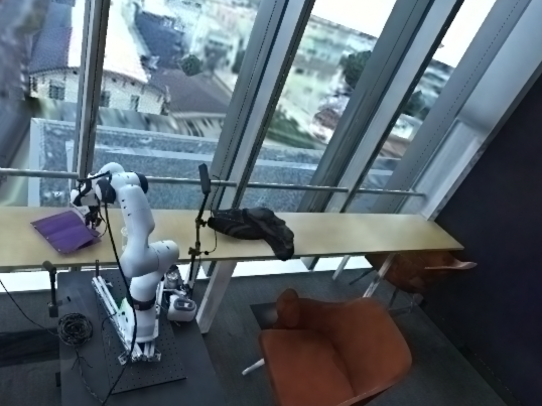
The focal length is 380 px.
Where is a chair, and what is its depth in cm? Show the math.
Location: (358, 360)
Edge pixels: (267, 372), (403, 338)
Size in the image = √((403 − 267)² + (372 − 338)²) = 140 px
True size ≈ 76.3 cm
Distance = focal length × true size ÷ size in the image = 380 × 76.3 ÷ 140 = 207.1 cm
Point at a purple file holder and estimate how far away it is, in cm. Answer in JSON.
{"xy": [76, 236], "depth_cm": 205.4}
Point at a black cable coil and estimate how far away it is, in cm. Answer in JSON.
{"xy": [85, 334], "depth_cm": 158.8}
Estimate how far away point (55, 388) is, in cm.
211.6
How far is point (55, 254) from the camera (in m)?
1.922
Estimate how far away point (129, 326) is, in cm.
159.7
